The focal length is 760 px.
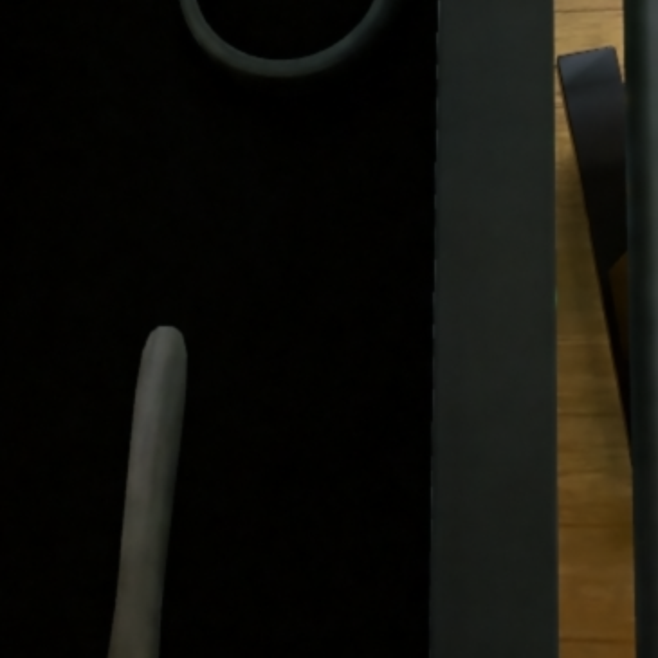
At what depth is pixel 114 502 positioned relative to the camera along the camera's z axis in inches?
11.73

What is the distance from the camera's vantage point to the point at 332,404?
0.28 meters

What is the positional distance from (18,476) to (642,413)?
0.24 m

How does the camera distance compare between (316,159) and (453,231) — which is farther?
(316,159)

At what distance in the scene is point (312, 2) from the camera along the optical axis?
30.0 centimetres

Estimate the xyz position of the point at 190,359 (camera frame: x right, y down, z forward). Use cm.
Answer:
(-5.1, 1.1, 29.7)

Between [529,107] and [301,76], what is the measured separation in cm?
15.9

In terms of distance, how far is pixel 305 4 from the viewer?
0.987 ft

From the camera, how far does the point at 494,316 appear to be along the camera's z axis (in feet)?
0.45

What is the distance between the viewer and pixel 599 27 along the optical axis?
3.199 ft

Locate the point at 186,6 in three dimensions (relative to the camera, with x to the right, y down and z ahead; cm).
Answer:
(-5.3, -12.4, 29.3)

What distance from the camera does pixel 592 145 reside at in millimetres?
834

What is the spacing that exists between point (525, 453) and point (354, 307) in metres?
0.16

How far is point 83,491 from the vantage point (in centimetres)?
30.1

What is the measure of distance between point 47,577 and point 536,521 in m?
0.23

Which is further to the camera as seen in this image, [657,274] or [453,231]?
[657,274]

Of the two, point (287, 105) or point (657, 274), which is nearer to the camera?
point (657, 274)
